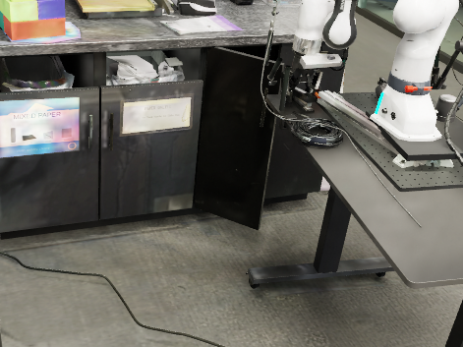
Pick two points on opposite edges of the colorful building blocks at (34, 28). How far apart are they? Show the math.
Actual size ≈ 20.9 cm
Opposite edges: (4, 26), (65, 30)
Apparent size = √((65 - 4)² + (30 - 26)²) = 61 px
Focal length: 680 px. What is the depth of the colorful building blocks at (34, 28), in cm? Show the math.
Depth = focal length · actual size / apparent size = 680 · 20.9 / 61 = 233.0 cm
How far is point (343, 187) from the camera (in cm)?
179.3
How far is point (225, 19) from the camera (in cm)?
268.9
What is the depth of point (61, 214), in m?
2.697
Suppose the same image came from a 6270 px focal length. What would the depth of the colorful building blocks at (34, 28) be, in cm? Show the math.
Depth = focal length · actual size / apparent size = 6270 · 20.9 / 61 = 2148.2 cm
